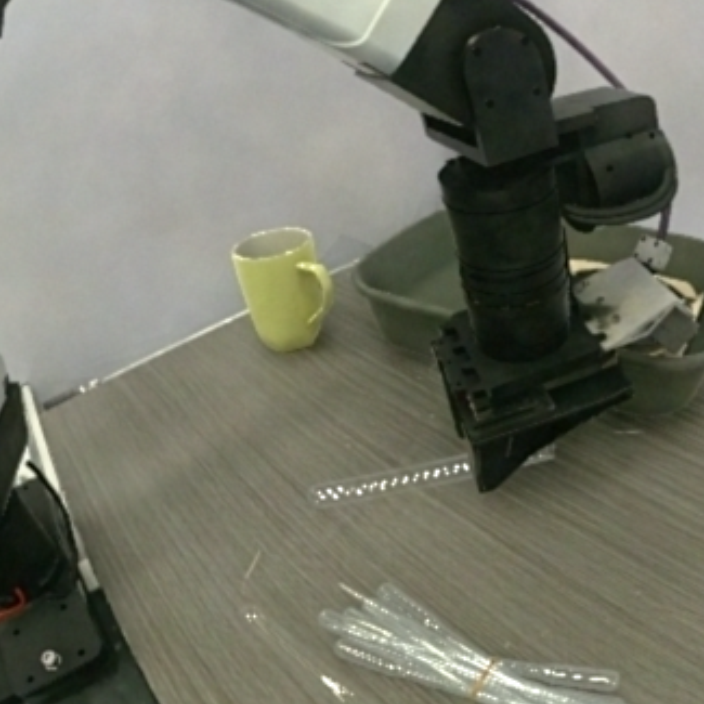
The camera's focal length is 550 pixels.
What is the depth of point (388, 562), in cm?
33.1
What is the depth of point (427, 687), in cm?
25.3
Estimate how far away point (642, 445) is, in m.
0.38
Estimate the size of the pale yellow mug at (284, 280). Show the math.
True span: about 12.6 cm
Edges: (268, 230), (307, 347)
Span in pixels = sqrt((307 - 268)^2 + (347 - 230)^2) = 123 px
